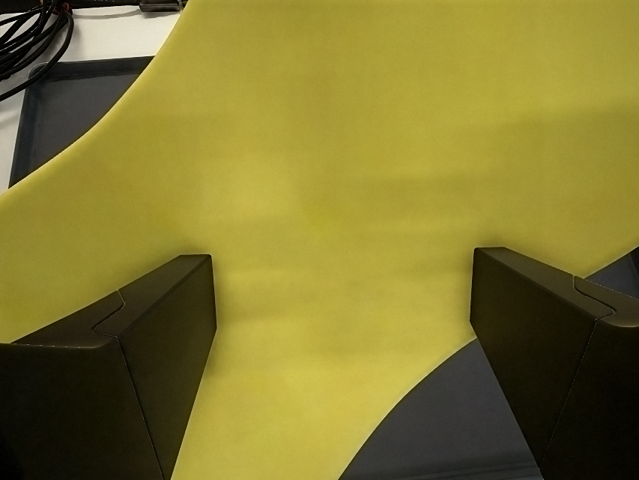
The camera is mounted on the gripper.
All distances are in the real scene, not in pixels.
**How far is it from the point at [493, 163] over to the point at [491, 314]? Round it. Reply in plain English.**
A string stretched from the point at [493, 163] to the point at [491, 314] would measure 3 centimeters.

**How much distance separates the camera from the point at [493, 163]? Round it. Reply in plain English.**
The depth of the point at [493, 163] is 9 centimeters.

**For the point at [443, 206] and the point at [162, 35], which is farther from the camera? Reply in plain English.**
Measured from the camera, the farther of the point at [443, 206] and the point at [162, 35] is the point at [162, 35].

